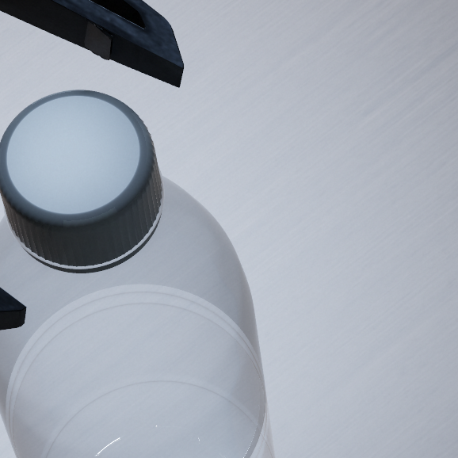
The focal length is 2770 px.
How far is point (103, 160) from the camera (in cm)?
50.9
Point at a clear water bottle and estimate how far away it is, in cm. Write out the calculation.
Location: (155, 440)
Endpoints: (4, 426), (262, 363)
Apparent span = sqrt((262 - 4)^2 + (426 - 363)^2) = 266 px
True span ≈ 5.5 cm
Distance from the camera = focal length * true span / apparent span = 2770 * 5.5 / 266 = 57.3 cm
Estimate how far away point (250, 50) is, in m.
0.727
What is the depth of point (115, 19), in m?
0.516
